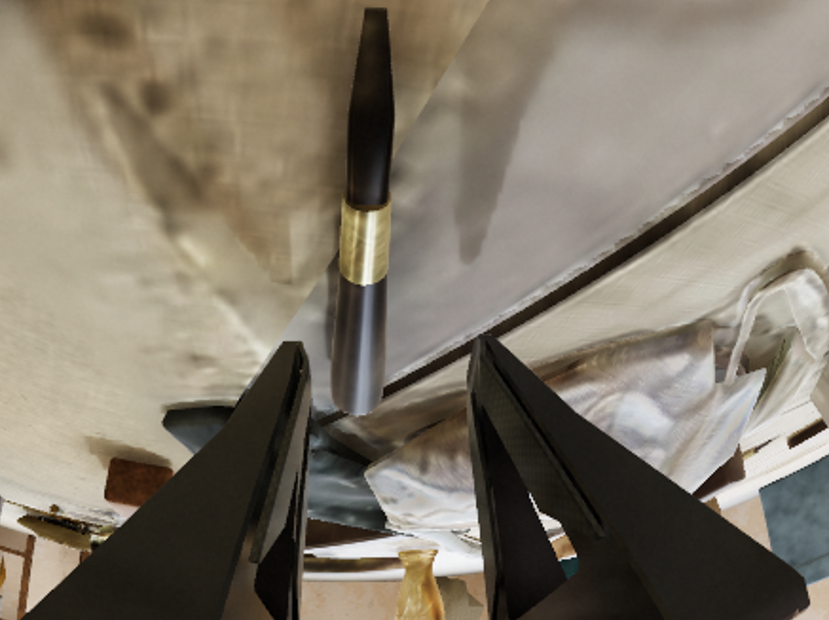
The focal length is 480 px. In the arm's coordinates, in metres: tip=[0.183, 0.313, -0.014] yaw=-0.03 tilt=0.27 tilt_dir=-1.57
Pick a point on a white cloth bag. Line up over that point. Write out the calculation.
White cloth bag: pixel (649, 412)
Where the gripper would land: (388, 297)
Offset right in the image ≈ 0.089 m
Offset up in the image ≈ -0.038 m
Image right, in the arm's axes = (cos(yaw), sin(yaw)) = (cos(-0.03), sin(-0.03)) = (1.000, -0.030)
Image up, in the arm's axes = (-sin(yaw), cos(yaw)) = (0.030, 1.000)
Move = offset right × image right + offset up × image up = 0.089 × (1.000, -0.030) + (-0.038) × (0.030, 1.000) = (0.088, -0.041) m
Target = tip + move = (0.183, 0.313) + (0.088, -0.041) = (0.271, 0.272) m
Distance to move = √(0.088² + (-0.041)²) = 0.097 m
Lined up to begin with (within 0.02 m)? 0.097 ≥ 0.02, so no
